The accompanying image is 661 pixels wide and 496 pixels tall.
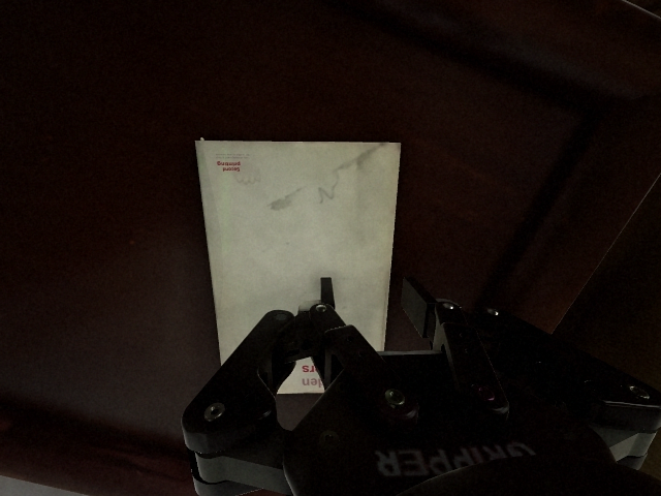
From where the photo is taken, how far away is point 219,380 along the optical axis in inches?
3.02

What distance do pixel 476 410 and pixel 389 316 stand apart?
12.7 cm

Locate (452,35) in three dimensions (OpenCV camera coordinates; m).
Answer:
(0.065, -0.113, 0.134)

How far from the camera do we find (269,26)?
0.464ft

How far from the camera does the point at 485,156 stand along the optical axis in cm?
16.0

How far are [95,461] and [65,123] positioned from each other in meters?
0.264

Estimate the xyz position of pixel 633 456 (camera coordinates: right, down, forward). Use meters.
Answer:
(0.091, 0.062, 0.076)

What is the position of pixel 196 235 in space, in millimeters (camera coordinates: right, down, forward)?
(-93, -9, 175)

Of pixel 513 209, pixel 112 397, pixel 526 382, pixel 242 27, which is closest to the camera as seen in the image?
pixel 526 382

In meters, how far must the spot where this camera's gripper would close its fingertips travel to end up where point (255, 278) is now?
0.076

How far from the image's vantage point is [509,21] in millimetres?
124

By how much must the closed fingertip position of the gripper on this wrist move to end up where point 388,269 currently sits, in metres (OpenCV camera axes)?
(0.017, -0.013, 0.004)

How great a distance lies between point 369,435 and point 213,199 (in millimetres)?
150

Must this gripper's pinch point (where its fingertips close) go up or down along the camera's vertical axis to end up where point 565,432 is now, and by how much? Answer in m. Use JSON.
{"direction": "down", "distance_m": 0.021}

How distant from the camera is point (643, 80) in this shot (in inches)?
5.14

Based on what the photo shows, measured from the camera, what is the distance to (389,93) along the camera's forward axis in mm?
150

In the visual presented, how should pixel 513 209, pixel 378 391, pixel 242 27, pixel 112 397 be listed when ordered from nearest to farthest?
1. pixel 378 391
2. pixel 242 27
3. pixel 513 209
4. pixel 112 397

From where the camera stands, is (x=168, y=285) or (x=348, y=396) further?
(x=168, y=285)

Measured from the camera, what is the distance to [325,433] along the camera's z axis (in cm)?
6.4

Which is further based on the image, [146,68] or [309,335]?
[146,68]

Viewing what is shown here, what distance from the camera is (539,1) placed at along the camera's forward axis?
0.388 ft

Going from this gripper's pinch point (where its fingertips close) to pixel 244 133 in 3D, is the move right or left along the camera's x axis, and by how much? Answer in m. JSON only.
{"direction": "left", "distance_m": 0.077}

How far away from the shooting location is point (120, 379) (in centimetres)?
20.9

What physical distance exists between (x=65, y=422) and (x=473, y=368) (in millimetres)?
333

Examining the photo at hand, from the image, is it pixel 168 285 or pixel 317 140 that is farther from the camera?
pixel 168 285

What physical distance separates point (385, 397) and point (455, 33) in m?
0.174

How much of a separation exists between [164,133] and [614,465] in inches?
8.44
